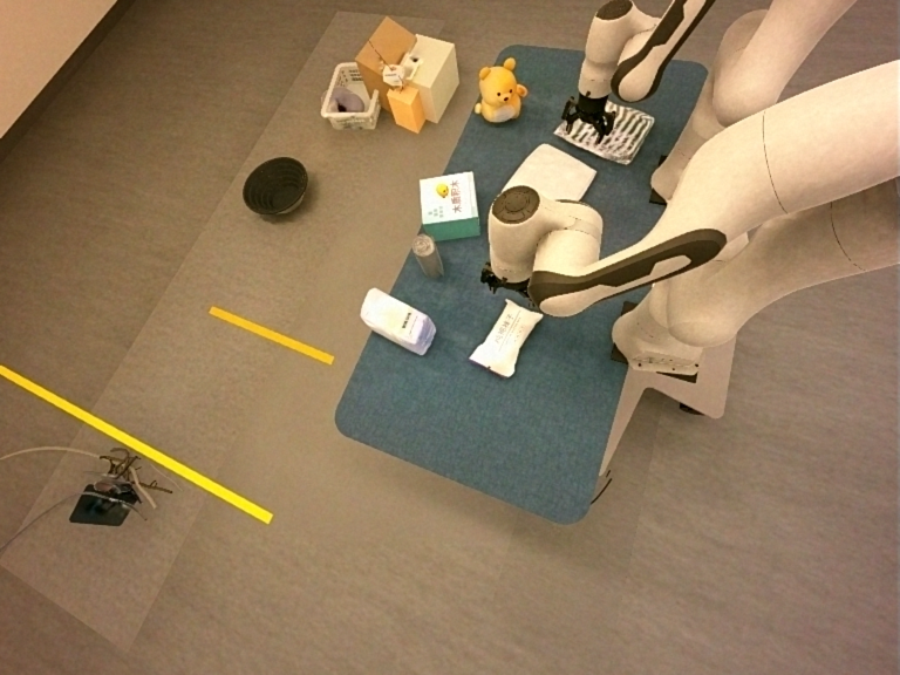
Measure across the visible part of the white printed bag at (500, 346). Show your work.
True span ≈ 20.0 cm
Edge pixels: (488, 371), (521, 307)
Span in the image = √((521 - 488)² + (371 - 307)²) = 72 px
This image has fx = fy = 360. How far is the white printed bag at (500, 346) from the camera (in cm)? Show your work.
Distance = focal length · true span / span in the image = 360 · 20.0 / 72 = 100.0 cm
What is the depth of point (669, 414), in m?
1.568
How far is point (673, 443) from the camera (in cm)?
153.1
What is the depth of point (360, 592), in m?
1.528
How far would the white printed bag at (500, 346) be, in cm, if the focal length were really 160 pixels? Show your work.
Distance = focal length · true span / span in the image = 160 · 20.0 / 72 = 44.4 cm
